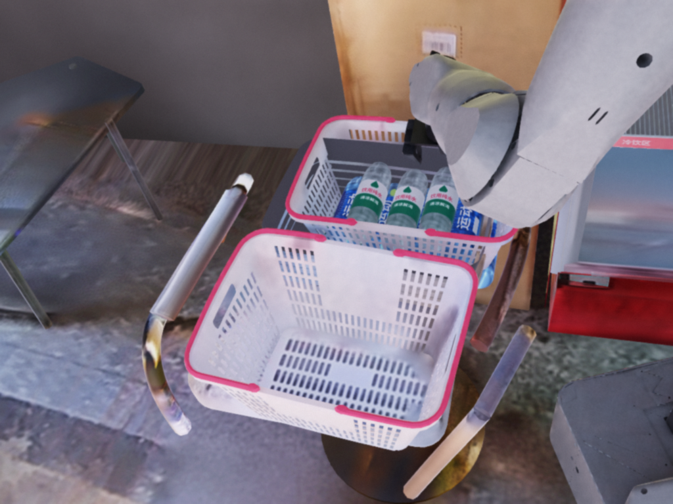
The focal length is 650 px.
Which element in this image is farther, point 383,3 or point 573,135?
point 383,3

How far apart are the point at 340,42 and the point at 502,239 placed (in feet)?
1.769

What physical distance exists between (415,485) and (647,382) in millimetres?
639

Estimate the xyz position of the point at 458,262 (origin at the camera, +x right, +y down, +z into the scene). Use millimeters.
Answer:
(203, 18, 1089)

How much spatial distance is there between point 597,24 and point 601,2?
0.015 m

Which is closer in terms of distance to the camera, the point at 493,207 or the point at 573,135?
the point at 573,135

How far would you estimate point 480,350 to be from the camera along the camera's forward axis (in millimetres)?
1040

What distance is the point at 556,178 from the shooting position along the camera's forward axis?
553 millimetres

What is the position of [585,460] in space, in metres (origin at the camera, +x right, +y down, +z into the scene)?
(0.498, 0.418, 1.310)

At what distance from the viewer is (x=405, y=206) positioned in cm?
129.5

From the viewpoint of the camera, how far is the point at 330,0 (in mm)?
1278

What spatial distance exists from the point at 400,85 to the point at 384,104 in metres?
0.063

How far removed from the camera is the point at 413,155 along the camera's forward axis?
114.6 cm

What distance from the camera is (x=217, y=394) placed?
1277 mm

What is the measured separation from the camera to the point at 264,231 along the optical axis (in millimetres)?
1198

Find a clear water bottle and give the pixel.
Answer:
[412,200]

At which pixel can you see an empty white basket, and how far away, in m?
(346, 291), 1.226 m

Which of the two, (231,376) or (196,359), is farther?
(231,376)

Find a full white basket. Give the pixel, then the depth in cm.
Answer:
[339, 123], 141.6 cm

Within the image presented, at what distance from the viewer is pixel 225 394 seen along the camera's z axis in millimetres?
1272
